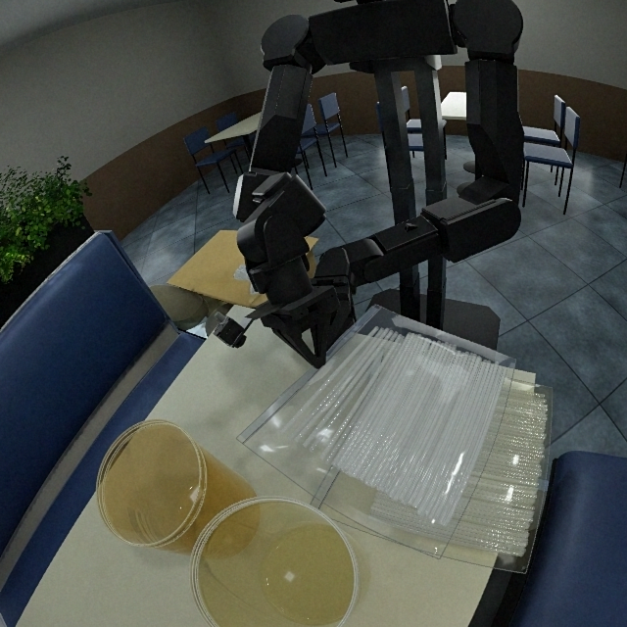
**Between point x=555, y=426 and the yellow clear container near x=288, y=553, which is at greater depth?**
point x=555, y=426

**does point x=148, y=404 sit closer to the lens than point x=267, y=404 does
True or false?**
False.

**what depth is point x=416, y=611 at
Measure in mm. Digits only.**
247

